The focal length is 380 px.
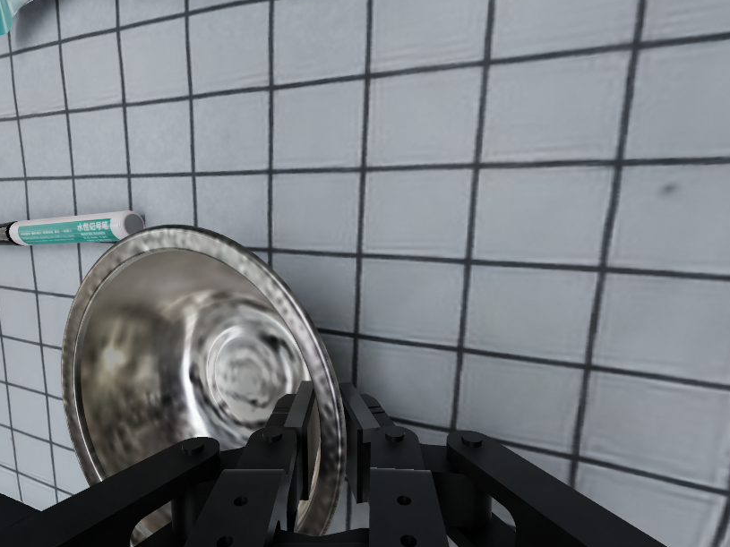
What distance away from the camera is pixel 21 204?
24.9 cm

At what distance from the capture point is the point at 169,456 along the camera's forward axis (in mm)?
84

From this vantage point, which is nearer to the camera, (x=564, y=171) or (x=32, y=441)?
(x=564, y=171)

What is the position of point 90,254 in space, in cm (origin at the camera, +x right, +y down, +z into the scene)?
(-17.5, -1.1, 23.3)

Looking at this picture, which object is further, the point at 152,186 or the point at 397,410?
the point at 152,186

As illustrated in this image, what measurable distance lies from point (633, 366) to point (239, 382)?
162 mm

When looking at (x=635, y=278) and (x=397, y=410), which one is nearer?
(x=635, y=278)

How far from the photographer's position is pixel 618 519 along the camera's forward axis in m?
0.070

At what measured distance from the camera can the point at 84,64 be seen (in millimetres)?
216

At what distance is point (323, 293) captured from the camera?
0.604 feet

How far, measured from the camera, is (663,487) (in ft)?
0.483

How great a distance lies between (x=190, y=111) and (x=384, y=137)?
10.7cm

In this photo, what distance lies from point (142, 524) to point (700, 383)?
220mm

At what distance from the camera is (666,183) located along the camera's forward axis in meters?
0.140

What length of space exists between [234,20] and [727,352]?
0.243 meters

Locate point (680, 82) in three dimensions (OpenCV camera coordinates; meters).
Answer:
(0.104, -0.063, 0.137)

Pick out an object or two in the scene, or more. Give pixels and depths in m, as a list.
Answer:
- green marker (89, 231): 0.209 m

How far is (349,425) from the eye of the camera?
0.109 metres
